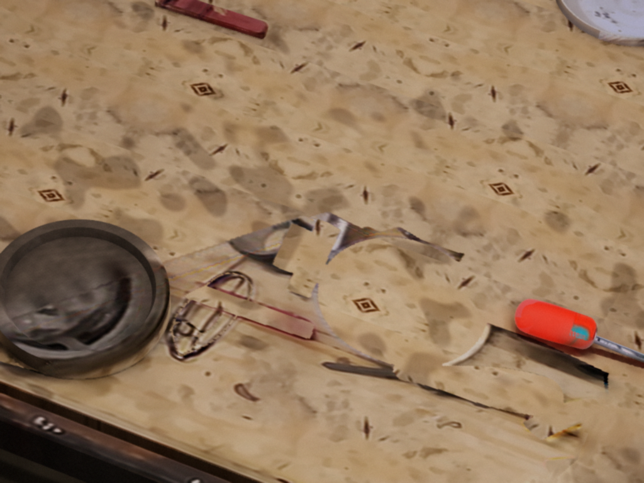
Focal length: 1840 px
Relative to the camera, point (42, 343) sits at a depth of 116 cm.
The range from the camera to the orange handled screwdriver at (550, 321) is 120 cm.
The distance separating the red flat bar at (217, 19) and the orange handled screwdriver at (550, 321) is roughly 37 cm.
